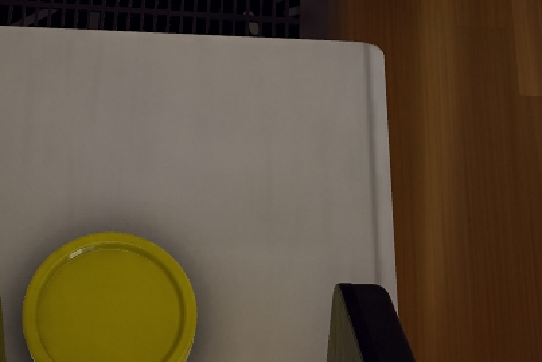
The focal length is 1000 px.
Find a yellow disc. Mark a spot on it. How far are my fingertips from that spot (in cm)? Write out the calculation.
Where the fingertips would meet: at (166, 340), depth ≈ 13.1 cm
Yellow disc: at (102, 342), depth ≈ 18.2 cm
Forward = object depth - fingertip depth = 18.2 - 13.1 = 5.1 cm
Right of the fingertips ≈ -1.1 cm
Down from the fingertips ≈ 0.5 cm
Total distance = √(forward² + right² + down²) = √(5.1² + (-1.1)² + 0.5²) = 5.2 cm
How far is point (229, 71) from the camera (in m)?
0.210
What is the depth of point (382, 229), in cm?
19.8
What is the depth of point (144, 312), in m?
0.184
